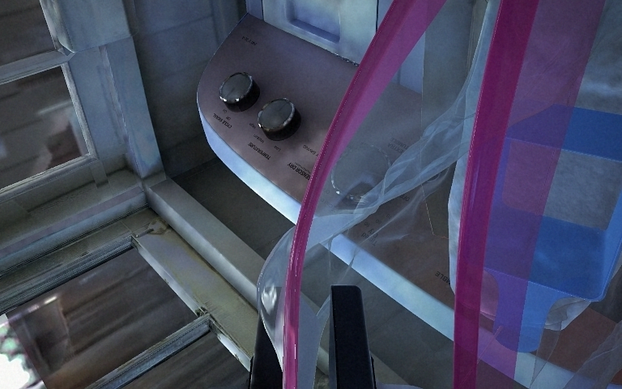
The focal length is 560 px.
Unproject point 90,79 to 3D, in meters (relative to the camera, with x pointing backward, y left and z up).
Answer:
(-0.884, 0.346, 0.181)

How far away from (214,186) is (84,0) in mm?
403

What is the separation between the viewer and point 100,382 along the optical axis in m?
0.766

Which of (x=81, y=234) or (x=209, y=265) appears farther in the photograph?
(x=81, y=234)

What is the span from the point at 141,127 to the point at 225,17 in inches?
9.71

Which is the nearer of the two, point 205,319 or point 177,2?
point 205,319

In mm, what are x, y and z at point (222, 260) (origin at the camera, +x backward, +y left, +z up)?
(-890, 140, -104)

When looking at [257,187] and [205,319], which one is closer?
[257,187]

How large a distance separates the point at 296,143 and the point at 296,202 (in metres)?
0.083

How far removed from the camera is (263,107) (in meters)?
0.707

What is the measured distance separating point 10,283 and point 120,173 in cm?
25.1

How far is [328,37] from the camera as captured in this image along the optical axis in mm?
738

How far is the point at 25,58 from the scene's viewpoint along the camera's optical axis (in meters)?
0.821

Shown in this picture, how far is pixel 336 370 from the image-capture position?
0.341 feet

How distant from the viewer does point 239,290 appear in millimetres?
888

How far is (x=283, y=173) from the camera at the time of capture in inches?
26.45

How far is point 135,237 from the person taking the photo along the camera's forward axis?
99.7 cm

